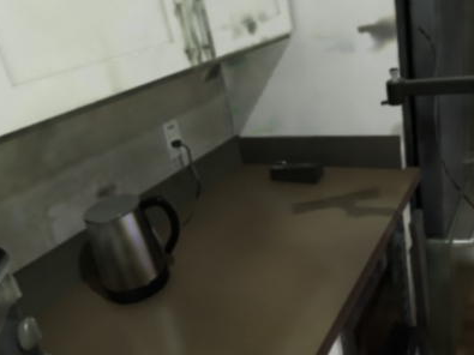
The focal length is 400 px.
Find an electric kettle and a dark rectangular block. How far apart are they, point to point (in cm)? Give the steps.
Electric kettle: pixel (137, 262), depth: about 85.2 cm
Dark rectangular block: pixel (287, 175), depth: about 127.5 cm
Difference in the image plane: about 42.7 cm
Depth difference = 127.5 - 85.2 = 42.3 cm
Straight-line distance = sqrt(difference in the image plane^2 + depth difference^2) = sqrt(42.7^2 + 42.3^2) = 60.1 cm
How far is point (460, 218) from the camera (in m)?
1.40
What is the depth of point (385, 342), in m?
1.08
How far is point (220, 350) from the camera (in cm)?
69.7
